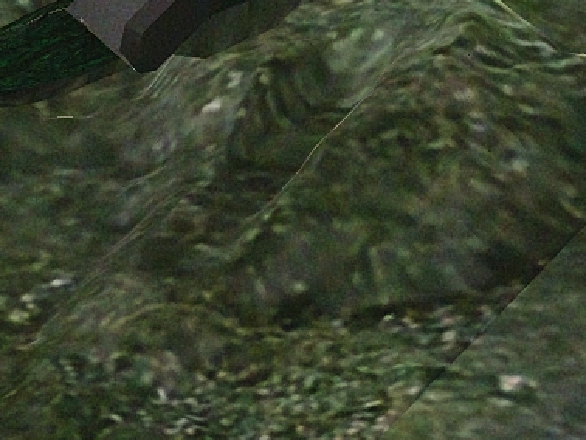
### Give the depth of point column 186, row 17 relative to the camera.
1.90 m

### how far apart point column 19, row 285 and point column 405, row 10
0.23 m

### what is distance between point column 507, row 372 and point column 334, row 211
0.11 m

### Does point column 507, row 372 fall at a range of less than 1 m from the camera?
no

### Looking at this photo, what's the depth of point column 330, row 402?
2.00 m

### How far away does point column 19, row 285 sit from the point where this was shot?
2.06 m

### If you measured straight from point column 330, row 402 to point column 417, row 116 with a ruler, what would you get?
0.15 m

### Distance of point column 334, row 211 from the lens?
2.05 m

